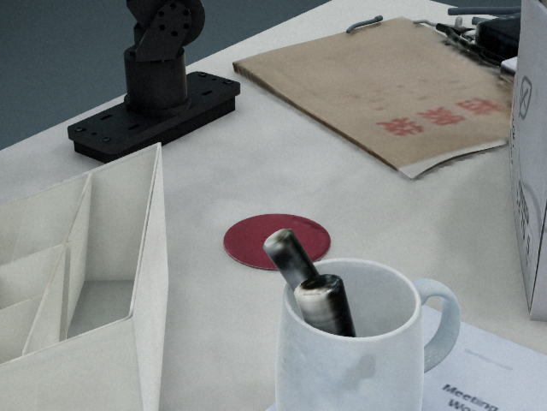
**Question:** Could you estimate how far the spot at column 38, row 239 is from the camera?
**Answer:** 73.1 centimeters

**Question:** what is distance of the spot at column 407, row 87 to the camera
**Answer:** 109.3 centimeters

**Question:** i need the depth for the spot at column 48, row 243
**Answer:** 73.3 centimeters

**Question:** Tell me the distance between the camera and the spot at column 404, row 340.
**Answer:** 52.9 centimeters

